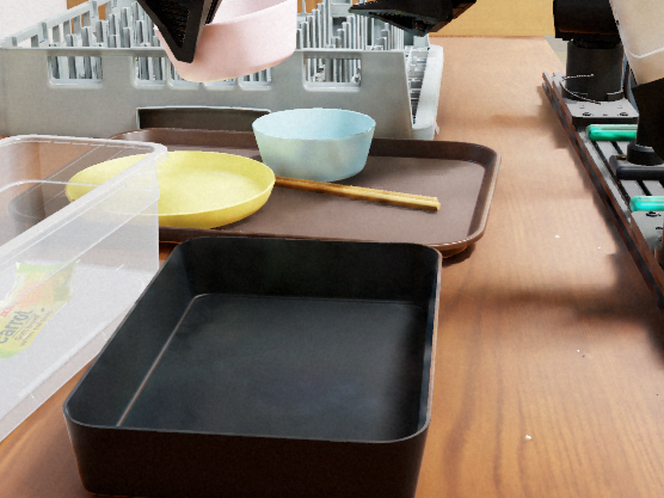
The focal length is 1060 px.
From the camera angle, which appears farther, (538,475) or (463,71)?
(463,71)

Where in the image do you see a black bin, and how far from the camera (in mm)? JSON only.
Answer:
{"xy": [190, 368], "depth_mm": 663}

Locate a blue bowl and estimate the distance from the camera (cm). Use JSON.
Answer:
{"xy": [349, 137], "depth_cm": 98.4}

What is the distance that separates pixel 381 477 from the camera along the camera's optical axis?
50.9 centimetres

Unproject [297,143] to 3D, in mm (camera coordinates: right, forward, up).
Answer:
(-31, 978, 97)

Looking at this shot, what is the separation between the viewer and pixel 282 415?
608 millimetres

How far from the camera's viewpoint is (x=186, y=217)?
865 mm

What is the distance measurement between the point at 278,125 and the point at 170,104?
6.10 inches

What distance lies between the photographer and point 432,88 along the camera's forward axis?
1314mm

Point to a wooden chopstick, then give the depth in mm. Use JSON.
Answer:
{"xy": [332, 190], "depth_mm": 968}

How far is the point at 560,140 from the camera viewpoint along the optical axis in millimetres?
1161

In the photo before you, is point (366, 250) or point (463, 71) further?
point (463, 71)

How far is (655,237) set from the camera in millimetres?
780

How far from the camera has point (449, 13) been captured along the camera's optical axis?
888 millimetres

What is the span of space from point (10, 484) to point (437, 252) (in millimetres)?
321

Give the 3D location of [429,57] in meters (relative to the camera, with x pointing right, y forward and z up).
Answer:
(0.137, 1.497, 0.269)

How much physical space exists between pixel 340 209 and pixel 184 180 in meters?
0.167

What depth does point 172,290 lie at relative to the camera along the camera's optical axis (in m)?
0.720

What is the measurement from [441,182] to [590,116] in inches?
8.33
